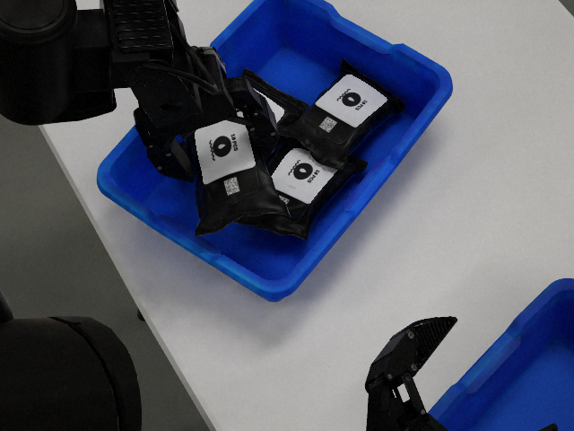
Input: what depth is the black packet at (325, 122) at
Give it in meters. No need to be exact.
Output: 1.3
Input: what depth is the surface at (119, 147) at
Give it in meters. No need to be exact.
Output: 1.2
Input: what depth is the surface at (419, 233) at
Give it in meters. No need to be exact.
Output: 1.3
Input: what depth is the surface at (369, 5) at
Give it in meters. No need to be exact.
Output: 1.4
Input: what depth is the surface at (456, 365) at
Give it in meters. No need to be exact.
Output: 1.2
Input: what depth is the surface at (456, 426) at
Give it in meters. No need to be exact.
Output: 1.1
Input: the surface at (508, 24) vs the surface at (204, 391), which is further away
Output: surface at (508, 24)
